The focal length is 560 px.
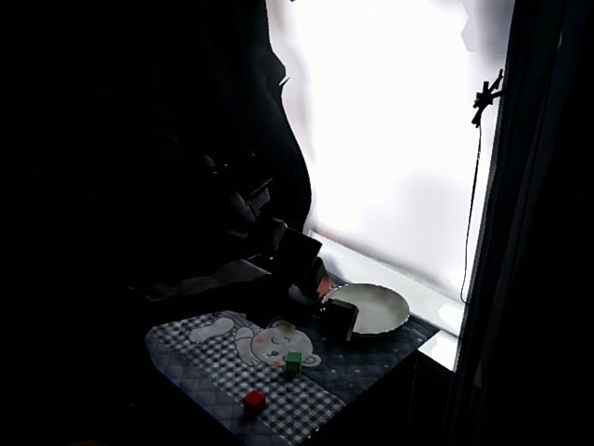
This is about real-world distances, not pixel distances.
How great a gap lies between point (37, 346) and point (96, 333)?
1.802 ft

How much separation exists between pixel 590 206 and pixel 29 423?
2234 millimetres

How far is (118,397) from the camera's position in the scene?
624mm

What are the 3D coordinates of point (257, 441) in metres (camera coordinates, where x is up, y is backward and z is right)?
(-0.372, -0.958, -0.067)

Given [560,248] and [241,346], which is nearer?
[241,346]

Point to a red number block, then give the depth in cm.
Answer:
[258,403], 100.2 cm

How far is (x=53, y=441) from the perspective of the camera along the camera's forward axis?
1145mm

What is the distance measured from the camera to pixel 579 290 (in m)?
2.53

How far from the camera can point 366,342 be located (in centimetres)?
119.7

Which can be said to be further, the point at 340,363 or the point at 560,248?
the point at 560,248

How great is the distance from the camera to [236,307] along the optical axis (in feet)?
2.40

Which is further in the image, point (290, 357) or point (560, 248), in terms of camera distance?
point (560, 248)

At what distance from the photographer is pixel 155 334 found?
1.22 meters

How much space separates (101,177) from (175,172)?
13.0cm

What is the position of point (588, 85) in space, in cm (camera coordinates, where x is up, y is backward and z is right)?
(54.9, -223.3, 117.0)

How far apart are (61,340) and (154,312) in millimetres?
99

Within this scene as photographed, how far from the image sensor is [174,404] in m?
1.33

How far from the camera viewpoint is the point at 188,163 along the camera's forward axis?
1053 millimetres
